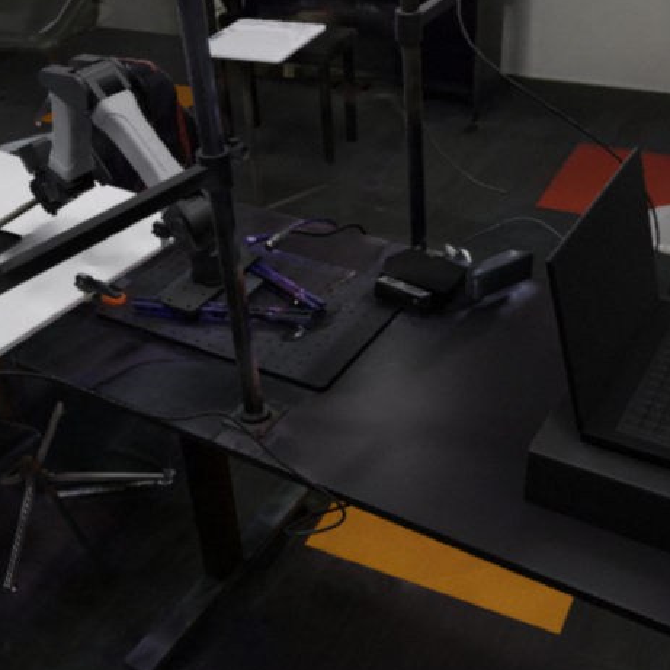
<question>Camera-to-point at x=433, y=499 range? Roughly is fine. Answer in a sentence.</question>
<answer>The distance from the camera to the point at x=433, y=499 is 1.2 m.</answer>
<question>Quick one: depth of the power brick at x=435, y=284? Roughly is fine. Answer in a sentence.</question>
<answer>In camera coordinates, the power brick at x=435, y=284 has a depth of 1.5 m.</answer>
<question>How much farther from the viewer is the point at x=343, y=584 than the point at x=231, y=350? Roughly is fine. Answer in a sentence.</question>
<answer>Relative to the camera, the point at x=343, y=584 is deeper than the point at x=231, y=350 by 0.6 m.</answer>
